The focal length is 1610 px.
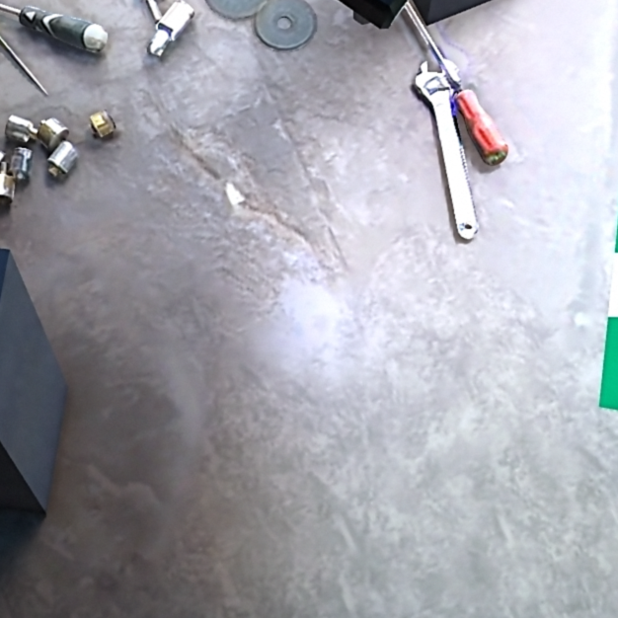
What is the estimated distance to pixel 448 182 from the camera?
185.6 cm

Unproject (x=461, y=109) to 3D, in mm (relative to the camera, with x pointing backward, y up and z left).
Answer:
(-1869, 233, -178)

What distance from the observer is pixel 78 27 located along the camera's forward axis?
1.877 meters

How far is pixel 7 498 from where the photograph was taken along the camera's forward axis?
165.5 cm

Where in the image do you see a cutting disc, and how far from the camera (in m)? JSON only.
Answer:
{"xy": [265, 17], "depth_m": 1.924}

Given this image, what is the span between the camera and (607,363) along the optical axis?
1.790 meters

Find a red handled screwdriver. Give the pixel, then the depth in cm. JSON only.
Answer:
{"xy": [478, 130], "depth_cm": 185.2}

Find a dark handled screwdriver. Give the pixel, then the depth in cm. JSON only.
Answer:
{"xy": [75, 33], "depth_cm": 187.7}

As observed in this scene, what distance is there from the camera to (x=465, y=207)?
1.836 meters

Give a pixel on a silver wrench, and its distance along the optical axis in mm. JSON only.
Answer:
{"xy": [464, 202], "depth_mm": 1838}

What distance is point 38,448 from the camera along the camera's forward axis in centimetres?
162.0

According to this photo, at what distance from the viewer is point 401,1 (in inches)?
55.17

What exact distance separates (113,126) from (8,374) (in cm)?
50.7

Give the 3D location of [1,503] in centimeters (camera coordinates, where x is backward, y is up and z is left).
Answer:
(-168.8, -20.3, 32.0)

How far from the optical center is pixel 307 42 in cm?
191.4
